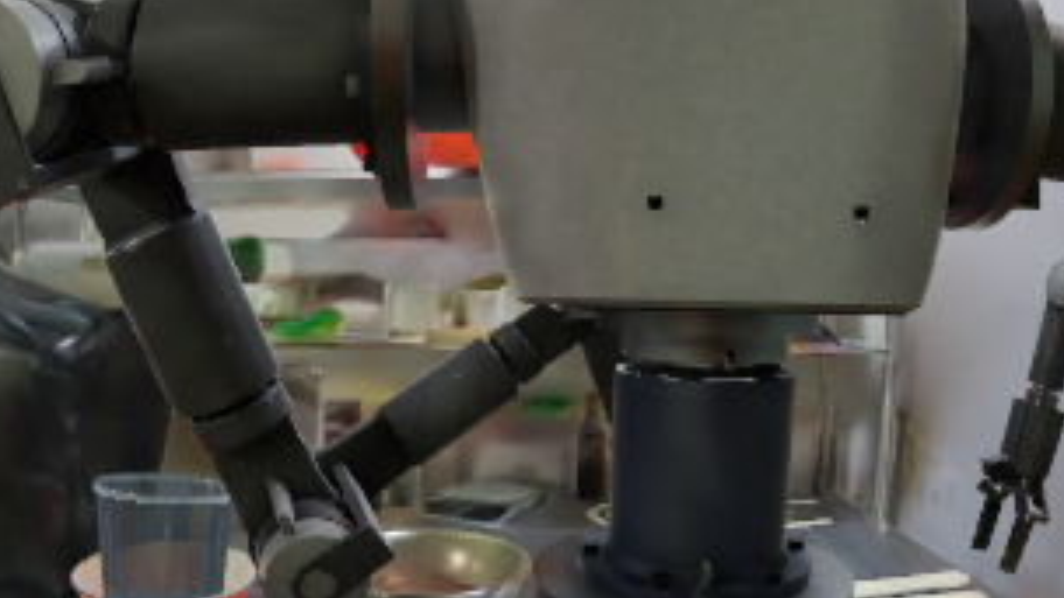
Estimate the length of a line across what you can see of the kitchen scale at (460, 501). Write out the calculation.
Physical size ≈ 20.3 cm
Edge pixels: (423, 503), (539, 503)
Apparent size = 539 − 423 = 116 px
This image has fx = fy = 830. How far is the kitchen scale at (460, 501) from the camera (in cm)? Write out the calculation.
Distance from the camera = focal length × physical size ÷ apparent size = 830 × 20.3 ÷ 116 = 145.2 cm
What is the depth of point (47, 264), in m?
1.184
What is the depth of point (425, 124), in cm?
42.3
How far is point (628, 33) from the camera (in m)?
0.338
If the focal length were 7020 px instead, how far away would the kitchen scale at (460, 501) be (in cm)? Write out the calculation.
Distance from the camera = focal length × physical size ÷ apparent size = 7020 × 20.3 ÷ 116 = 1228.5 cm
